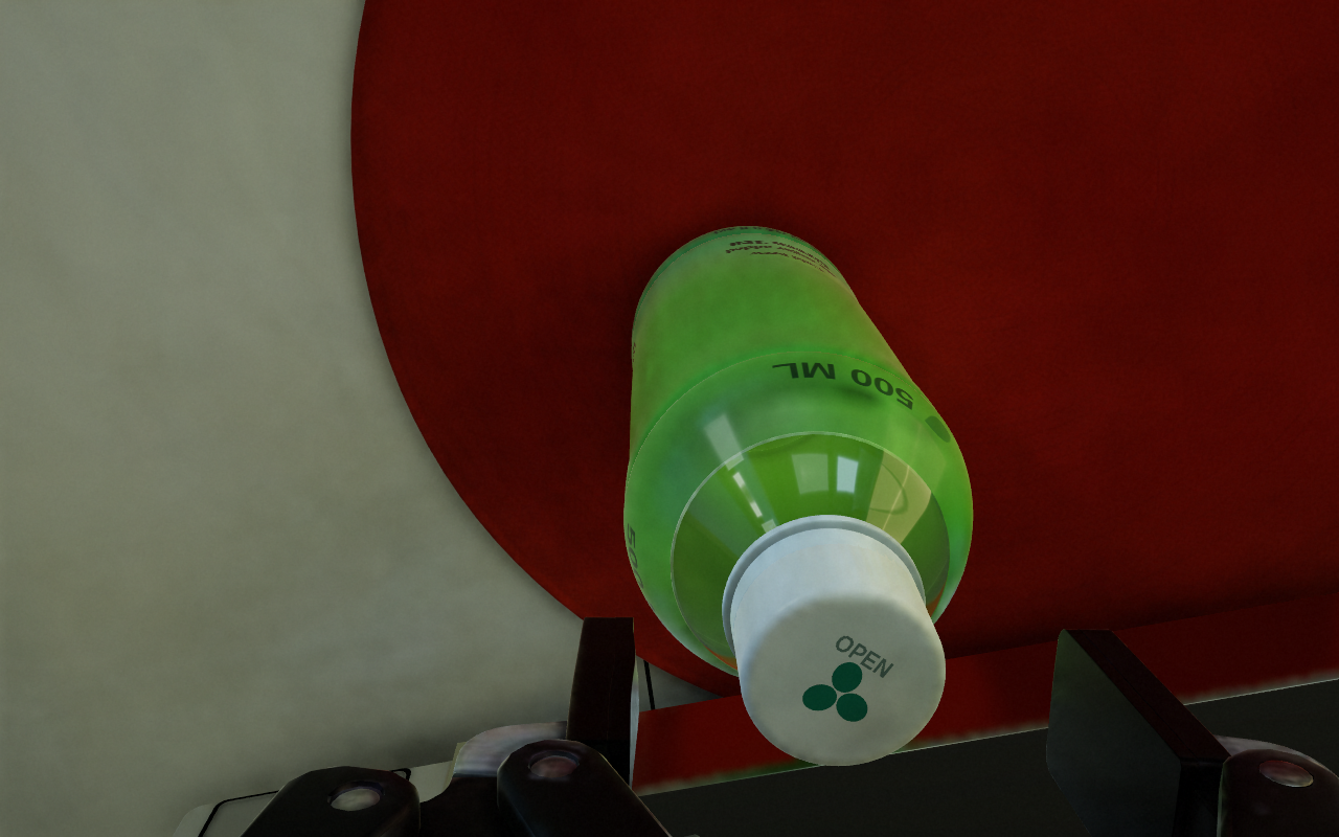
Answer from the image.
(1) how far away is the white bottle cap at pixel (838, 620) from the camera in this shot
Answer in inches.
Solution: roughly 7 inches
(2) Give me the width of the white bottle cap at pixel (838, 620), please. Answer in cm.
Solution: roughly 3 centimeters
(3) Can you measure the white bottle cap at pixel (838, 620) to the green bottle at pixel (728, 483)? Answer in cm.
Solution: roughly 4 centimeters
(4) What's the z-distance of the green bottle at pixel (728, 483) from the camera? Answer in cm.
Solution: roughly 20 centimeters
